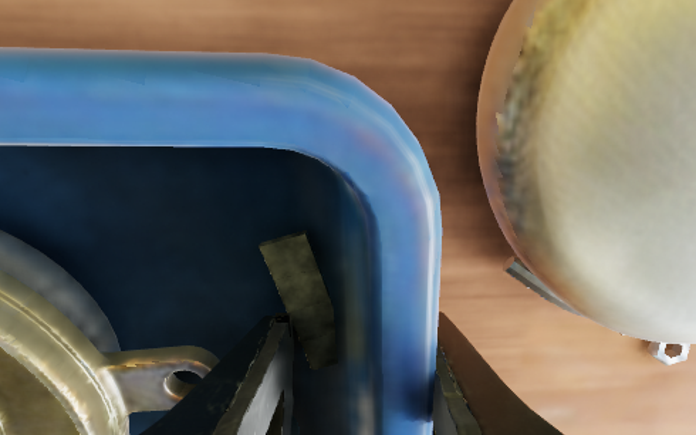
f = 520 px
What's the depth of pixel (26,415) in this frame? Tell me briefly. 3.5 in or so.
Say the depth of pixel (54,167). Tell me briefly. About 3.5 in from the camera.
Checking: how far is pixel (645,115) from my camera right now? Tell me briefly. That's 2.5 in.
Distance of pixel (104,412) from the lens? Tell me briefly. Somewhere near 3.4 in.
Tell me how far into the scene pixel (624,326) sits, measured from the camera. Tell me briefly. I'd say 3.0 in.
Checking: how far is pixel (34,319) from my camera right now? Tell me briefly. Close to 3.1 in.
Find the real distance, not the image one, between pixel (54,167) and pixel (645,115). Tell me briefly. My estimate is 3.5 in.
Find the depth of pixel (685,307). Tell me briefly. 2.8 in or so.
